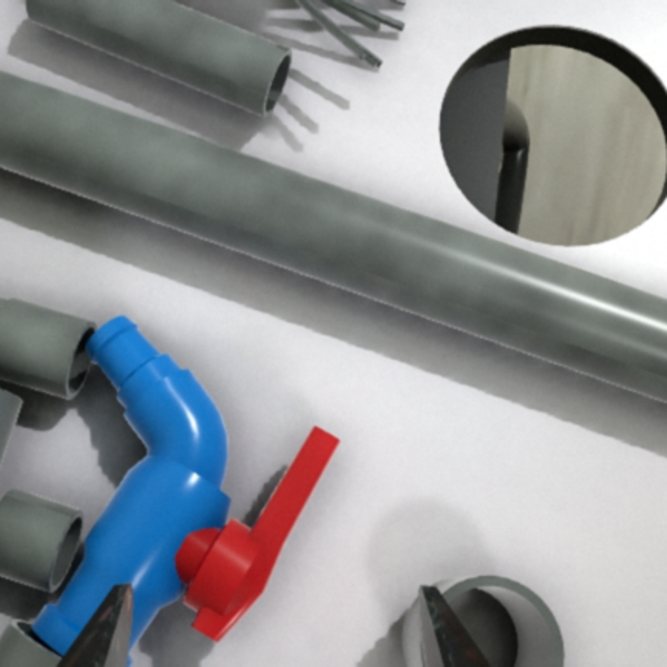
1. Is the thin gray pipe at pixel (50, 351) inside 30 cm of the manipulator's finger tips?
yes
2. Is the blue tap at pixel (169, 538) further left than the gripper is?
yes
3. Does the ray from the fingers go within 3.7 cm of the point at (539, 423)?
no
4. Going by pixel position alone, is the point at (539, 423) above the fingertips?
Yes.
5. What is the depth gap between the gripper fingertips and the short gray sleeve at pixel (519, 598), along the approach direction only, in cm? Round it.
5 cm in the pointing direction.
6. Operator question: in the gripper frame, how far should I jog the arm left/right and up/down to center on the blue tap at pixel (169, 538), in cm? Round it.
Move the gripper 3 cm left and 3 cm down.
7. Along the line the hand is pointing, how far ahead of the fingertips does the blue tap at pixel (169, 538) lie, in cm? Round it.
About 6 cm along the axis.
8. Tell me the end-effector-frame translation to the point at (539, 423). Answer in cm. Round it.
In gripper coordinates, the offset from the fingertips to the point at (539, 423) is 7 cm right, 3 cm down and 10 cm forward.
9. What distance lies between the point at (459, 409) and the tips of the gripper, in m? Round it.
0.12 m, roughly.
